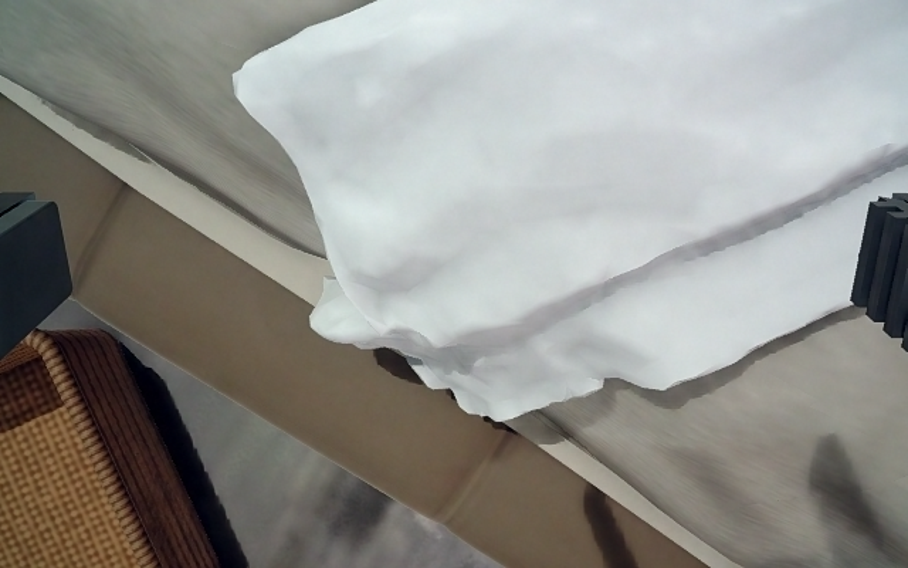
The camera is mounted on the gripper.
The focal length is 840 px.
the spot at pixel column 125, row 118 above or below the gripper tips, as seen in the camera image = above
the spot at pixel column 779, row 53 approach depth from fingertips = 0.114 m
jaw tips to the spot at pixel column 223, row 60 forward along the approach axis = 0.184 m
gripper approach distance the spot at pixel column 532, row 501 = 0.257 m
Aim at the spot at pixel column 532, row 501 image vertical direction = down
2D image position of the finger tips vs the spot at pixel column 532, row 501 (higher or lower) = higher
